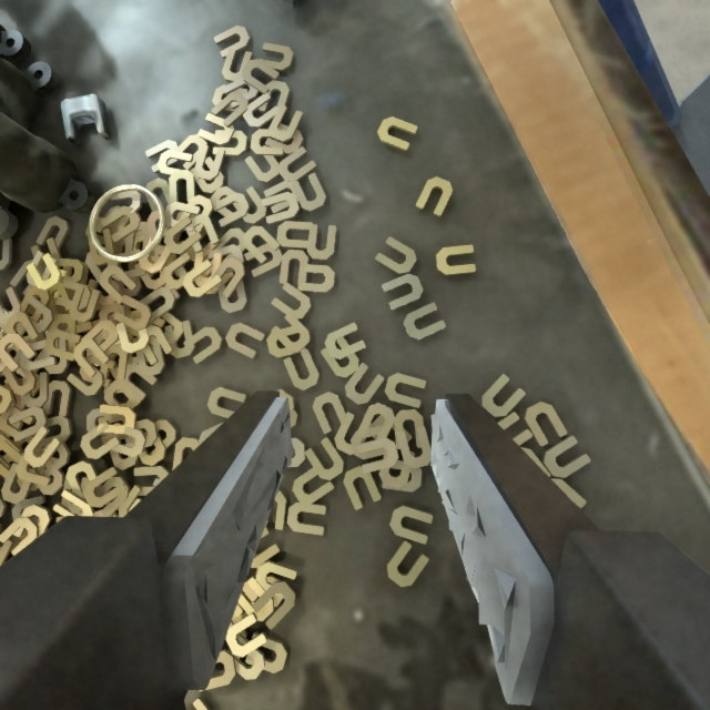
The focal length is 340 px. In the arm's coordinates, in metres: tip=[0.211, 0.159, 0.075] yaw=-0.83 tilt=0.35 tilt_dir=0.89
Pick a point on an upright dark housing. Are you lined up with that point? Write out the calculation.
Upright dark housing: at (38, 182)
Where the gripper would land: (369, 413)
Offset right in the image ≈ -0.109 m
Offset up in the image ≈ 0.073 m
Image right, in the arm's axes = (cos(yaw), sin(yaw)) = (cos(-0.83), sin(-0.83)) = (0.675, -0.738)
Image up, in the arm's axes = (-sin(yaw), cos(yaw)) = (0.738, 0.675)
Move = offset right × image right + offset up × image up = -0.109 × (0.675, -0.738) + 0.073 × (0.738, 0.675) = (-0.020, 0.130) m
Goal = tip + move = (0.211, 0.159) + (-0.020, 0.130) = (0.191, 0.289) m
Distance to move = √((-0.020)² + 0.130²) = 0.132 m
Lined up (within 0.02 m)? 0.132 ≥ 0.02, so no
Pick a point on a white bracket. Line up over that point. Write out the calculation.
White bracket: at (97, 109)
Where the gripper would land: (369, 413)
Offset right in the image ≈ -0.097 m
Offset up in the image ≈ 0.104 m
Image right, in the arm's axes = (cos(yaw), sin(yaw)) = (cos(-0.83), sin(-0.83)) = (0.675, -0.738)
Image up, in the arm's axes = (-sin(yaw), cos(yaw)) = (0.738, 0.675)
Move = offset right × image right + offset up × image up = -0.097 × (0.675, -0.738) + 0.104 × (0.738, 0.675) = (0.011, 0.142) m
Goal = tip + move = (0.211, 0.159) + (0.011, 0.142) = (0.222, 0.301) m
Distance to move = √(0.011² + 0.142²) = 0.142 m
Lined up before moving (within 0.02 m)? 0.142 ≥ 0.02, so no
